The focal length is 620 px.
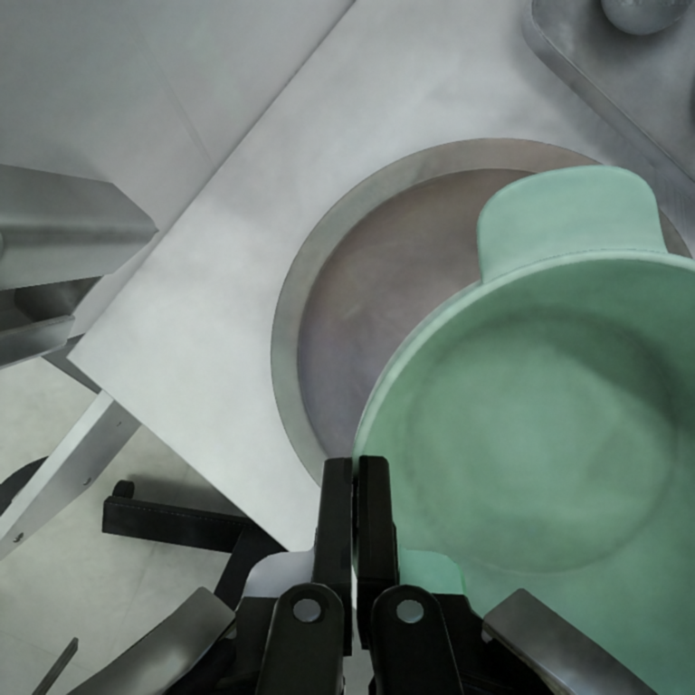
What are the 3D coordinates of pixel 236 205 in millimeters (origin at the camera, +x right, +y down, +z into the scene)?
(-42, -53, 234)

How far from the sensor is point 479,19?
0.708 ft

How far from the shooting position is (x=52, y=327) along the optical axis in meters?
0.15

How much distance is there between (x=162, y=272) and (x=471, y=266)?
0.442ft

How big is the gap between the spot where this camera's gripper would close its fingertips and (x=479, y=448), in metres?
0.06

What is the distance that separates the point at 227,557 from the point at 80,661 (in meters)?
0.42

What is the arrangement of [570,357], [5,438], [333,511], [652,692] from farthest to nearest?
1. [5,438]
2. [570,357]
3. [333,511]
4. [652,692]

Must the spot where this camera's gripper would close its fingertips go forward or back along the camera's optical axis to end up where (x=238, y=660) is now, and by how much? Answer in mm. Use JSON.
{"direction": "back", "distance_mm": 48}

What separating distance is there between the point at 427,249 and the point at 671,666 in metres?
0.18

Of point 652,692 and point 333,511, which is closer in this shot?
point 652,692

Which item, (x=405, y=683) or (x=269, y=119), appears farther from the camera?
(x=269, y=119)

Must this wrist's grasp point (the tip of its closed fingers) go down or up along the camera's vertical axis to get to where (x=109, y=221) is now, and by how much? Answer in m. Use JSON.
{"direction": "up", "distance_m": 0.063}

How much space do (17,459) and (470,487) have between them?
1.28 metres

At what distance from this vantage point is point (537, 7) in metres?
0.20

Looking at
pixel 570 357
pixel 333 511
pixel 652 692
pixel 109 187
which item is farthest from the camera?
pixel 570 357

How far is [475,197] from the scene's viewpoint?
0.25m

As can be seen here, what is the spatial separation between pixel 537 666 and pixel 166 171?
16.7 cm

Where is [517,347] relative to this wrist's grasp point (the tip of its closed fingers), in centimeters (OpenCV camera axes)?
(4.9, -3.4, 3.5)

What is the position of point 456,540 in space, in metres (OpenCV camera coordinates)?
(0.034, 0.060, 0.194)

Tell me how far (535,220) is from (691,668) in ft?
0.41

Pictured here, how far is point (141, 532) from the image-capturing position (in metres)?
1.16

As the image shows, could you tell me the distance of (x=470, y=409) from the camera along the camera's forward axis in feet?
0.61

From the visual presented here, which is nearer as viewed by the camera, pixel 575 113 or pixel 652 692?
pixel 652 692

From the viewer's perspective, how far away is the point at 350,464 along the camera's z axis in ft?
0.46

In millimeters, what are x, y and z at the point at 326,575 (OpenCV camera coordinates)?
(-4, 41, 111)

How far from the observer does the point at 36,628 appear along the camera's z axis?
1318 mm

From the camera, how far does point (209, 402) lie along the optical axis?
0.817 ft
